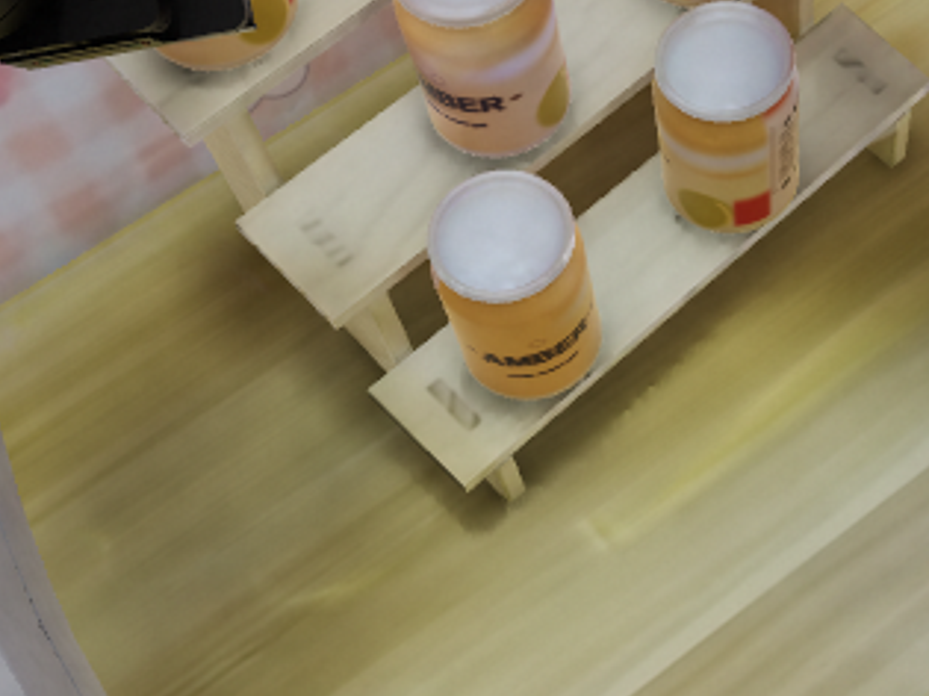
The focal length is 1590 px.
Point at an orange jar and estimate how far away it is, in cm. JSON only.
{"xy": [700, 89], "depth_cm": 66.6}
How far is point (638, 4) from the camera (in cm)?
72.6
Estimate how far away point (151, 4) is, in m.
0.445
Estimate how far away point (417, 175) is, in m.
0.692
